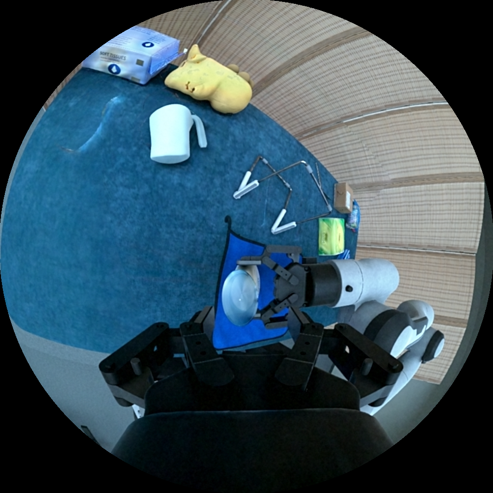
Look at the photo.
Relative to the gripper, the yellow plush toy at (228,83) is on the left.
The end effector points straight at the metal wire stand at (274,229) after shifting 6.4 centimeters right and 10.0 centimeters up.
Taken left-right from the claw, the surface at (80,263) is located 30.0 centimeters left.
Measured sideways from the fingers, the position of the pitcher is 13.2 centimeters left.
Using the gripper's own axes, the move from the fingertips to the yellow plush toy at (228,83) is 4.4 centimeters left, 41.5 centimeters up and 11.4 centimeters forward.
